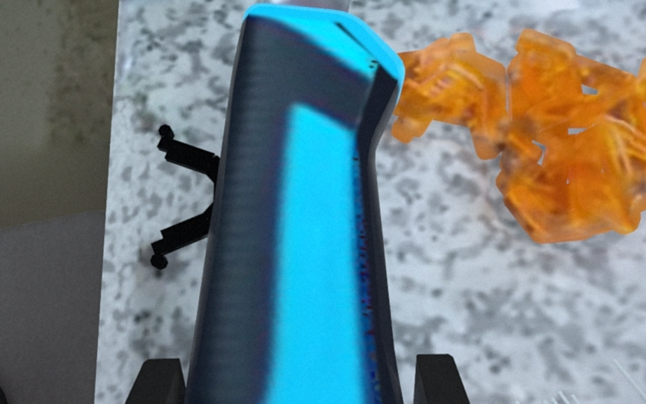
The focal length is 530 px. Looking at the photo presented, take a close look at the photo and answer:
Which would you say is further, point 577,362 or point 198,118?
point 198,118

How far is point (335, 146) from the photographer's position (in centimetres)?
12.1

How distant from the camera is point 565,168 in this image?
0.194 m

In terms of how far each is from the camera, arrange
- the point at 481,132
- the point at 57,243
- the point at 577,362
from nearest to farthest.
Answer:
the point at 577,362 → the point at 481,132 → the point at 57,243

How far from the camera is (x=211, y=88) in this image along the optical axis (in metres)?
0.212

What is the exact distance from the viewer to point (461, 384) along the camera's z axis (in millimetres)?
100

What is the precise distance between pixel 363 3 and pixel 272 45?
0.111 metres

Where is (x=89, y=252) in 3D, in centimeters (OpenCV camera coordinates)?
(-30.1, 6.5, 67.9)

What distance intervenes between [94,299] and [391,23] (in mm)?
574

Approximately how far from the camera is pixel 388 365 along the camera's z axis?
10.6cm

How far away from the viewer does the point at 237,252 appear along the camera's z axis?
113 mm

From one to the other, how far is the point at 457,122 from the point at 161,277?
0.411 ft

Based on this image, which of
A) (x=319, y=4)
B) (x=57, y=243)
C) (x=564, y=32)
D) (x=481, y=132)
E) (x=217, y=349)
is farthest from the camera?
(x=57, y=243)

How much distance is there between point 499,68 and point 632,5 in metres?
0.071

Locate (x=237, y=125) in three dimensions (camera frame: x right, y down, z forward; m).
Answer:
(-0.020, -0.018, 0.123)

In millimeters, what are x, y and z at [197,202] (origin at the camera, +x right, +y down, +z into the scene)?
(-47, 0, 197)

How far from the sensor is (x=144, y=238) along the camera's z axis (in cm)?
19.3

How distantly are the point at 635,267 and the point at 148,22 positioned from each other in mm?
212

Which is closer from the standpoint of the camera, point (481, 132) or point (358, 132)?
point (358, 132)

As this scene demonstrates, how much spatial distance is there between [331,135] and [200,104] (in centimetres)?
10.5

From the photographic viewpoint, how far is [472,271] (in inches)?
7.51

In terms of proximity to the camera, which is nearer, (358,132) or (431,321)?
(358,132)

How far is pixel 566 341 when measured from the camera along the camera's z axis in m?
0.184
